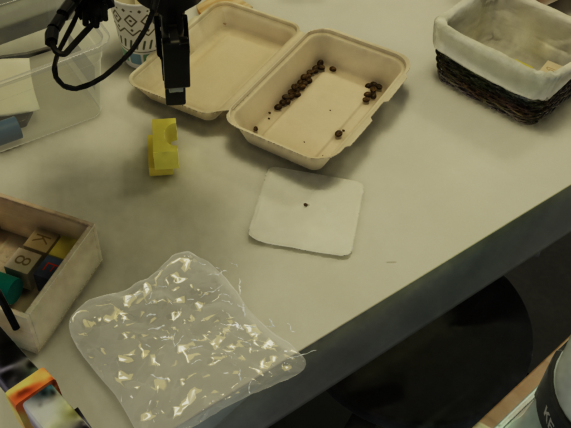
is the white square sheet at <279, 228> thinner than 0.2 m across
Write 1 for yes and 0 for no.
1

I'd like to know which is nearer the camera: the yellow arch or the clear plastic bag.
The clear plastic bag.

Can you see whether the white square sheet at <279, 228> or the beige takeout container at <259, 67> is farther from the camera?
The beige takeout container.

